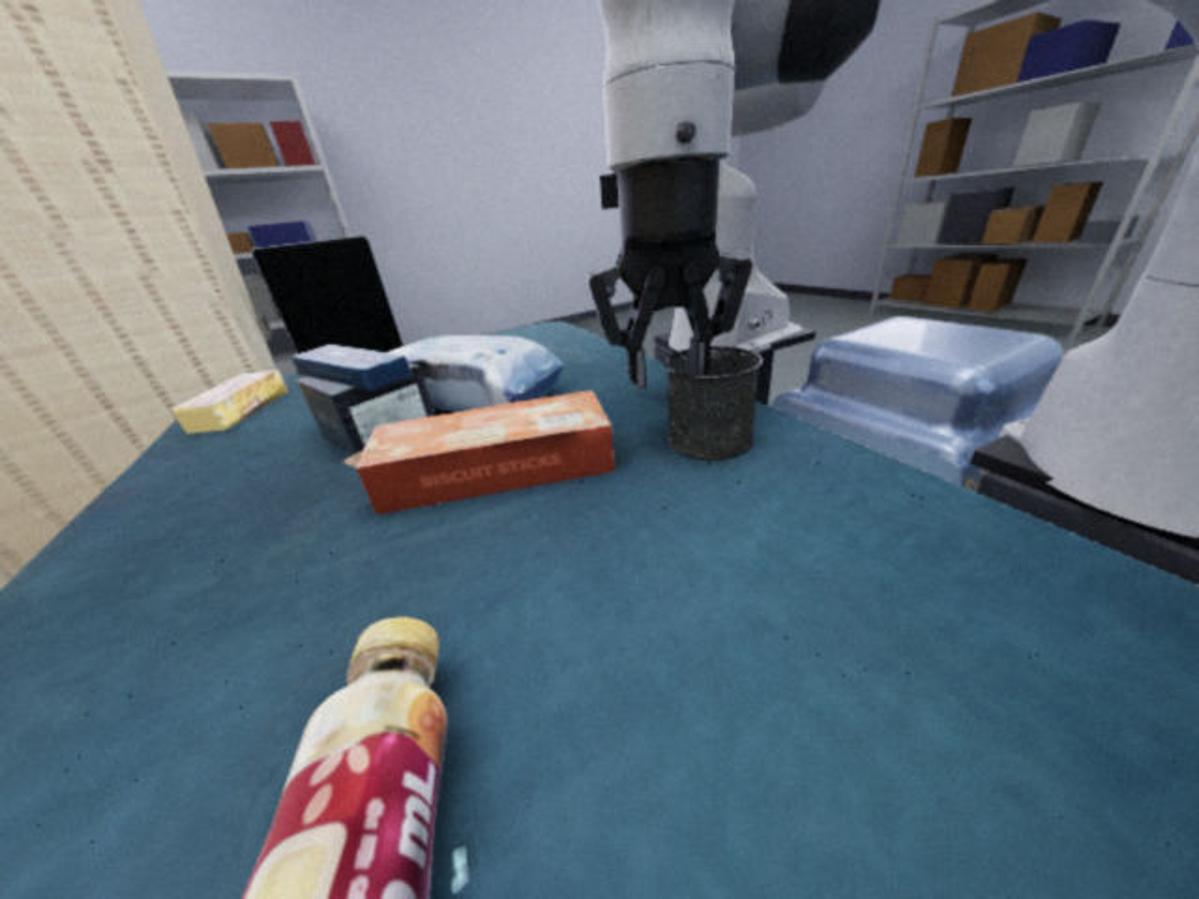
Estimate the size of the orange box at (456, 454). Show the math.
Real span ≈ 21.9 cm
Edges: (357, 473), (612, 427)
Span in the image = √((612 − 357)² + (473 − 427)²) = 259 px
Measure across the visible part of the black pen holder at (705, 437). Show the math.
Real span ≈ 7.7 cm
Edges: (669, 403), (754, 403)
Span in the image = 754 − 669 = 85 px
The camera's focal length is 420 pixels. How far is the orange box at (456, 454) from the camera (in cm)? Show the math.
Depth = focal length × real span ÷ span in the image = 420 × 21.9 ÷ 259 = 35.5 cm
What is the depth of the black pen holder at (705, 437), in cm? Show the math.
Depth = focal length × real span ÷ span in the image = 420 × 7.7 ÷ 85 = 38.0 cm
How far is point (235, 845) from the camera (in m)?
0.176
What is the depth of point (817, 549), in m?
0.287
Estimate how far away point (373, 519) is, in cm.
36.8
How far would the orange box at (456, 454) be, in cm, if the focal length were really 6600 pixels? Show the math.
Depth = focal length × real span ÷ span in the image = 6600 × 21.9 ÷ 259 = 558.1 cm
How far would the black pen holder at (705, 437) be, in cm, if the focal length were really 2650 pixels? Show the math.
Depth = focal length × real span ÷ span in the image = 2650 × 7.7 ÷ 85 = 240.1 cm
